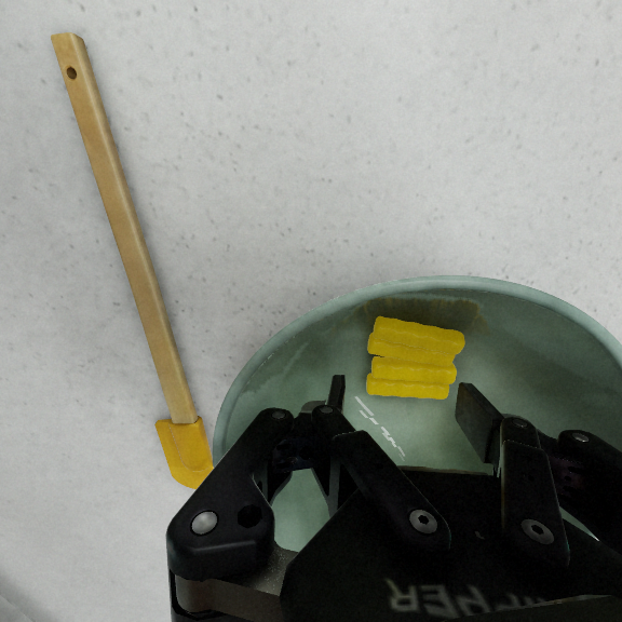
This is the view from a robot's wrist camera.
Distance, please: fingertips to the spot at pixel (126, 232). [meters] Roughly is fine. About 0.17m
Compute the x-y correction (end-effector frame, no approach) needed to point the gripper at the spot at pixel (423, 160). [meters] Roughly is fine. 0.01m right; 0.12m up
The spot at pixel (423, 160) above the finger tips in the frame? Yes
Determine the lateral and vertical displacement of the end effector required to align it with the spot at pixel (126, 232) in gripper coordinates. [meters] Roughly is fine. 0.15m left; 0.09m up
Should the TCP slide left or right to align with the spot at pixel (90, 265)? Left
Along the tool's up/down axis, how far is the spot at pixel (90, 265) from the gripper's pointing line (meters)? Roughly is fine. 0.07m up
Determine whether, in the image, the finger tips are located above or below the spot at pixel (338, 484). Above
